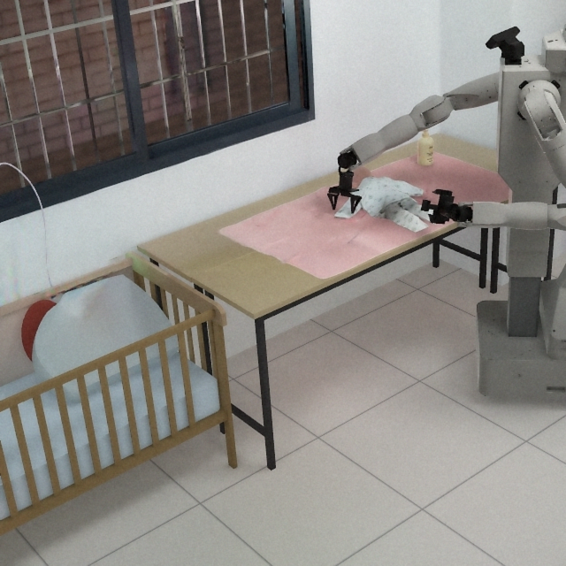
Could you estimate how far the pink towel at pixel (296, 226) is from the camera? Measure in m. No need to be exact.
around 4.2 meters
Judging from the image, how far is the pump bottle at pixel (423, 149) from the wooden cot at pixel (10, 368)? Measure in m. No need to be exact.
around 2.1 meters
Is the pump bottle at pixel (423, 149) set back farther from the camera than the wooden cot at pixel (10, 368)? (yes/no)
yes
